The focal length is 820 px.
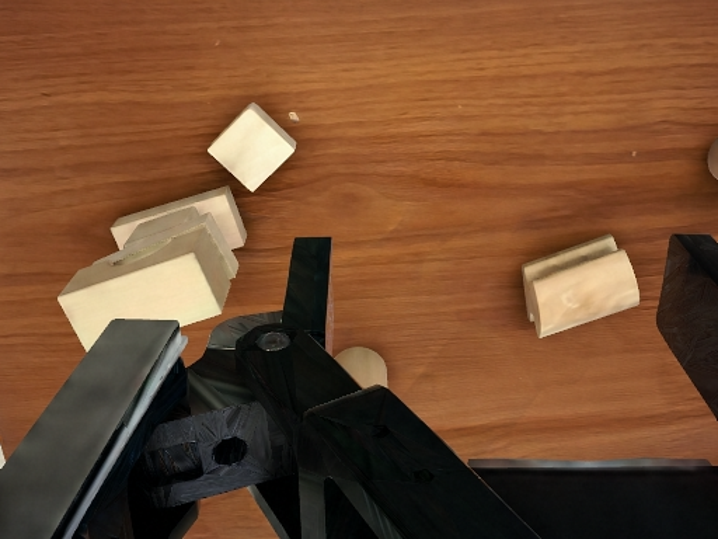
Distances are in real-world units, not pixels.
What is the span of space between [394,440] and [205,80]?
32.1cm

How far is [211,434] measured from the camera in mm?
115

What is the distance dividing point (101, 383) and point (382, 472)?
1.54 inches

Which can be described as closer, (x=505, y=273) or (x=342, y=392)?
(x=342, y=392)

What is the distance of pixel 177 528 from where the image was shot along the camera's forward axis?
0.118 metres

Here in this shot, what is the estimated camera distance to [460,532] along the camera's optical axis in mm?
80

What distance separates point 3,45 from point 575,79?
26.8cm

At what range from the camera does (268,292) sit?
0.429 m

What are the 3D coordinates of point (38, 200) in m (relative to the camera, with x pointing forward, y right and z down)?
(0.409, -0.161, -0.035)

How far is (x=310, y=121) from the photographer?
393 millimetres

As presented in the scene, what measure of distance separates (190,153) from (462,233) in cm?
14.2

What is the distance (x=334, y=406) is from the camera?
0.322 ft

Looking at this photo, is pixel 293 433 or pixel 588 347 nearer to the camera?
pixel 293 433

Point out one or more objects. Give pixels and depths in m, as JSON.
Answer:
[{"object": "flat block", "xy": [230, 261], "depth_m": 0.363}, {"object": "wooden block", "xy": [556, 289], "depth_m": 0.397}, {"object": "small square white block", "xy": [253, 145], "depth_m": 0.382}]

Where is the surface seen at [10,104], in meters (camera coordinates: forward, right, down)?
(0.390, -0.167, -0.079)

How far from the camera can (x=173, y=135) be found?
396mm

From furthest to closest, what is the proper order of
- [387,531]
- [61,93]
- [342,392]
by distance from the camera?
[61,93] > [342,392] > [387,531]

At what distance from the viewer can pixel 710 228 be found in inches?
16.35
